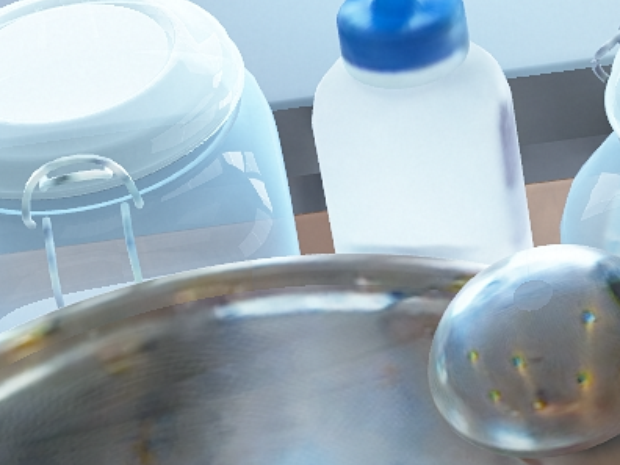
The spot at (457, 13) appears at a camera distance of 939 mm.
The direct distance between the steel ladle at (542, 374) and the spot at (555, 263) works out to 32 mm.
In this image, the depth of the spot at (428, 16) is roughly 937 mm.
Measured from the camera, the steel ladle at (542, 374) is 861 mm away.
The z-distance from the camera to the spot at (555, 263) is 879 mm.
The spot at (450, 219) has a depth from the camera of 953 mm.
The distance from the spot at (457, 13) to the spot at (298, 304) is 88 mm.
